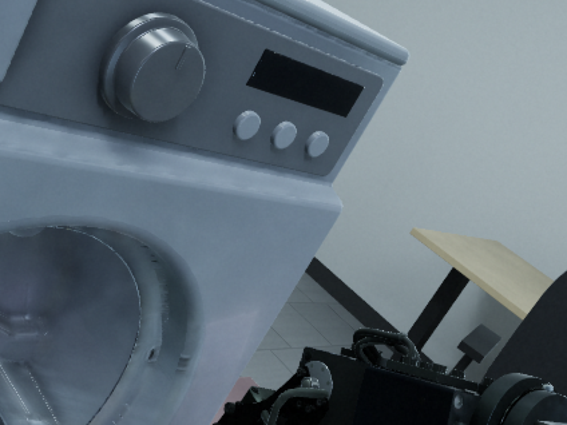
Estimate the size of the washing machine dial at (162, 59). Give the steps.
Physical span ≈ 4.8 cm
Edge pixels: (113, 109), (192, 30)
Span in pixels = √((192 - 113)² + (109 - 30)²) = 112 px
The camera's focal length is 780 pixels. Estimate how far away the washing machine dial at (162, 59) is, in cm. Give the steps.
Depth = focal length · physical span / span in pixels = 780 · 4.8 / 112 = 33.4 cm
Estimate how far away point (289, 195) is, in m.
0.434
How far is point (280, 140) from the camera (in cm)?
41.6
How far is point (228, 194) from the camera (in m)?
0.397
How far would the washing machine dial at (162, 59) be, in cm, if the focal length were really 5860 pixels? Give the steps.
Depth = focal length · physical span / span in pixels = 5860 · 4.8 / 112 = 251.1 cm
